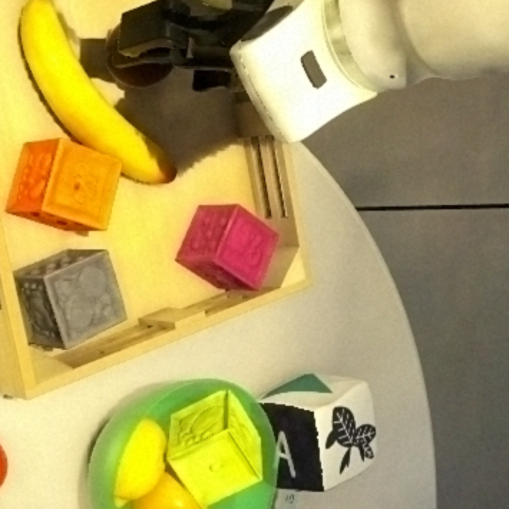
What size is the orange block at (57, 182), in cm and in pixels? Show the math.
Physical size ≈ 7.4 cm
Edges: (16, 171), (114, 198)
Size in the image = √((114 − 16)² + (198 − 171)²) = 102 px
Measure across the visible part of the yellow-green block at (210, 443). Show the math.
Physical size ≈ 7.6 cm
Edges: (191, 404), (235, 493)
Size in the image = √((235 − 191)² + (493 − 404)²) = 99 px
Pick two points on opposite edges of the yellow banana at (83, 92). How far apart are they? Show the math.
Physical size ≈ 15.5 cm
Edges: (25, 3), (141, 180)
Size in the image = √((141 − 25)² + (180 − 3)²) = 212 px
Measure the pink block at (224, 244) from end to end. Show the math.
Physical size ≈ 7.4 cm
Edges: (187, 228), (268, 263)
Size in the image = √((268 − 187)² + (263 − 228)²) = 88 px
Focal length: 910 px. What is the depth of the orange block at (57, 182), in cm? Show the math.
Distance from the camera = focal length × physical size / size in the image = 910 × 7.4 / 102 = 66.0 cm
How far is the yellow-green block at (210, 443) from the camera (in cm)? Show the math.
Distance from the camera = focal length × physical size / size in the image = 910 × 7.6 / 99 = 69.9 cm
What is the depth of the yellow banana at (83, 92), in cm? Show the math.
Distance from the camera = focal length × physical size / size in the image = 910 × 15.5 / 212 = 66.5 cm
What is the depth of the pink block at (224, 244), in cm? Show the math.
Distance from the camera = focal length × physical size / size in the image = 910 × 7.4 / 88 = 76.5 cm
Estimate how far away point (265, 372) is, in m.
0.824
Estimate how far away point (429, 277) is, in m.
1.367
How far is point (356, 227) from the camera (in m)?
0.915
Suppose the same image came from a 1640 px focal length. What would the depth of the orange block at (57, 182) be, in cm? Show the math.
Distance from the camera = focal length × physical size / size in the image = 1640 × 7.4 / 102 = 119.0 cm
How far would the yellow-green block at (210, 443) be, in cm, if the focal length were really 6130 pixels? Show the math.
Distance from the camera = focal length × physical size / size in the image = 6130 × 7.6 / 99 = 470.6 cm
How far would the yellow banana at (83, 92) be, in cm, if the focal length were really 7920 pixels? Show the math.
Distance from the camera = focal length × physical size / size in the image = 7920 × 15.5 / 212 = 579.1 cm
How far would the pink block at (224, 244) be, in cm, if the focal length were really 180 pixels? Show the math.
Distance from the camera = focal length × physical size / size in the image = 180 × 7.4 / 88 = 15.1 cm
